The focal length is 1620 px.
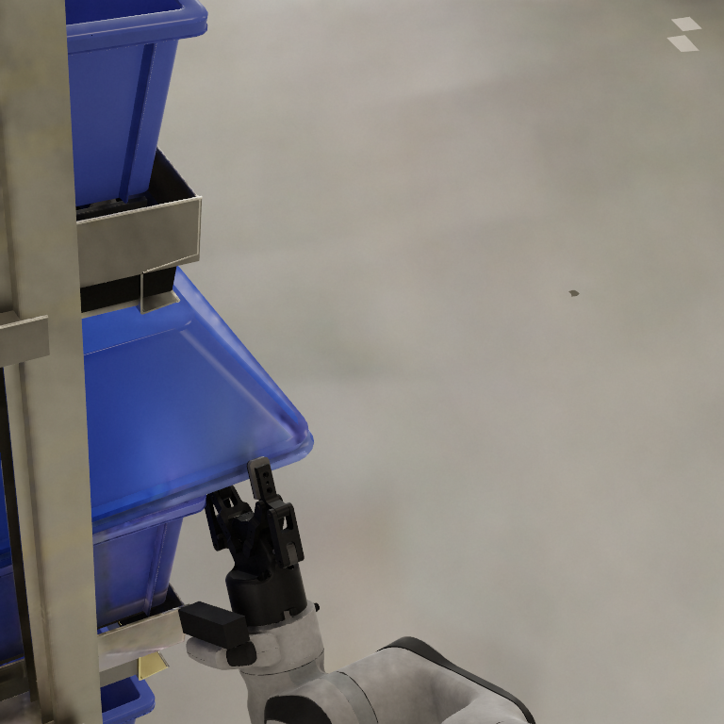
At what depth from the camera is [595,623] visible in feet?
8.719

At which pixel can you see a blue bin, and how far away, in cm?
[153,544], 158.9 cm

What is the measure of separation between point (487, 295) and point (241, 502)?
1588 millimetres

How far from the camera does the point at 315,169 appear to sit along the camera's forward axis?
335.8 cm

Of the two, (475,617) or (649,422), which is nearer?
(475,617)

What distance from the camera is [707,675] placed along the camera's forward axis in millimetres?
2612

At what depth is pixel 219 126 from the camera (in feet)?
11.214

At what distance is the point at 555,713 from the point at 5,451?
1453 millimetres

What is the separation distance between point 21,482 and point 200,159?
211.7 centimetres

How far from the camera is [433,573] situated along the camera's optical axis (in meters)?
2.692

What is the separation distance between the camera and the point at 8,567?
4.781 feet

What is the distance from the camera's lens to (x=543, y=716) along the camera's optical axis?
252.8 cm

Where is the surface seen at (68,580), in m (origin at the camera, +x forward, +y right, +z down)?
(1.391, -0.252, 0.187)

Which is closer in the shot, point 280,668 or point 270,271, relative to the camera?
point 280,668

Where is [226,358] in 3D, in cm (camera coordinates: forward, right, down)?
(157.7, -13.1, -0.3)

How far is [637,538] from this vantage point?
9.142 ft

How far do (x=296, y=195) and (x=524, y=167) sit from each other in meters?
0.501

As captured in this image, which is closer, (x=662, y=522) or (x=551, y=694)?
(x=551, y=694)
